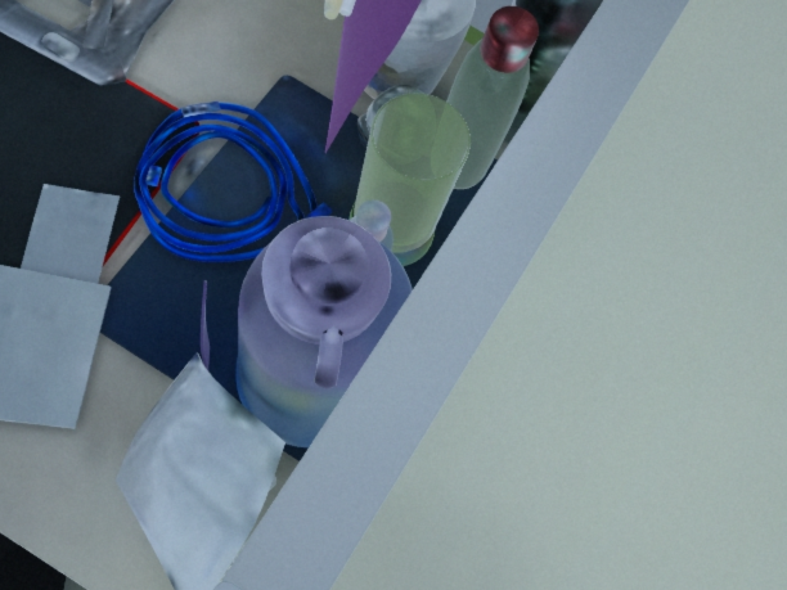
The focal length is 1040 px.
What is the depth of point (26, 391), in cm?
80.5
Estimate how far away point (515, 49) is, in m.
0.751
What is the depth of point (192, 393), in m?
0.731
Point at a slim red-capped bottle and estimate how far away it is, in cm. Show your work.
Pixel: (509, 41)
Edge pixels: (454, 83), (518, 111)
Size in the image = sqrt((518 - 454)^2 + (111 - 83)^2) = 70 px
True size: about 5.5 cm
Distance = focal length * true size / size in the image = 1040 * 5.5 / 70 = 81.7 cm
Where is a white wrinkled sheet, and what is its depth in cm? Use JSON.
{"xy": [219, 459], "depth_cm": 71.4}
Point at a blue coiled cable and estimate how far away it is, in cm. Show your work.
Pixel: (196, 113)
Edge pixels: (150, 232), (284, 141)
Size in the image = sqrt((284 - 150)^2 + (232 - 141)^2) = 162 px
True size: about 14.1 cm
Distance = focal length * true size / size in the image = 1040 * 14.1 / 162 = 90.5 cm
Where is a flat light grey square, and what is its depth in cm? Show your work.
Pixel: (53, 289)
Edge pixels: (13, 421), (75, 189)
Size in the image = sqrt((75 - 13)^2 + (421 - 189)^2) = 240 px
True size: about 20.2 cm
Distance = focal length * true size / size in the image = 1040 * 20.2 / 240 = 87.5 cm
